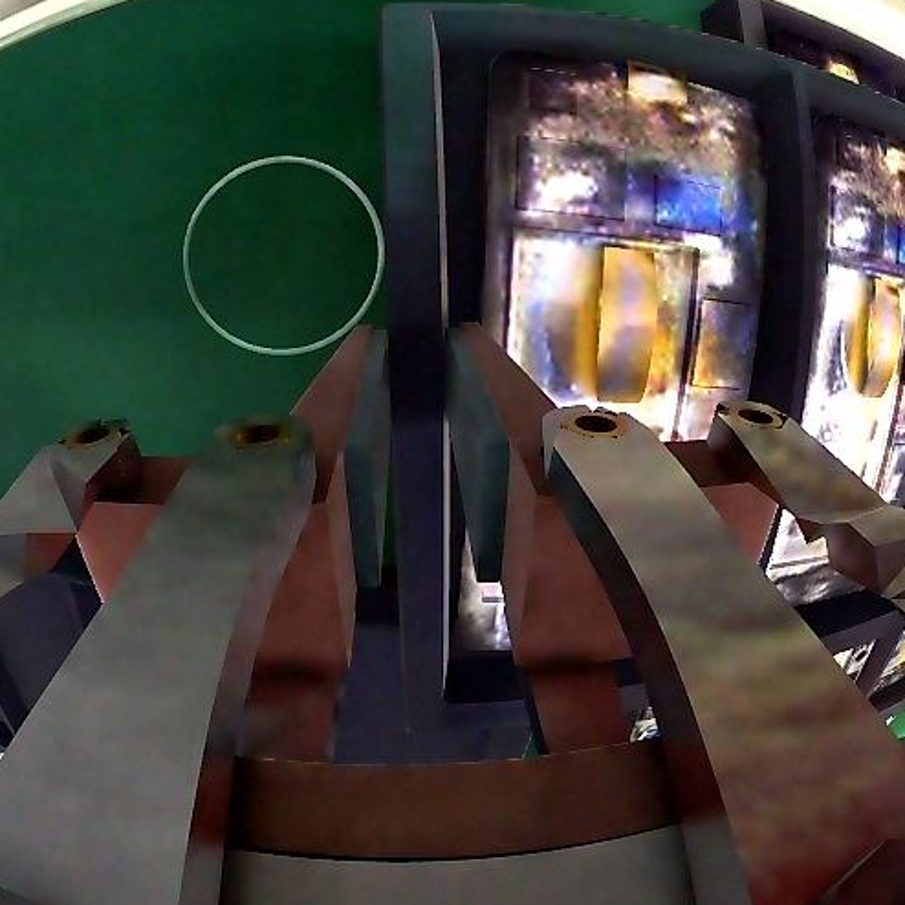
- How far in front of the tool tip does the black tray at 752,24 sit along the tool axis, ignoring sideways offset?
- 4.4 cm
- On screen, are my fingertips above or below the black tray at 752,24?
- below
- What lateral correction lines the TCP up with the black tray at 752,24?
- right: 11.1 cm
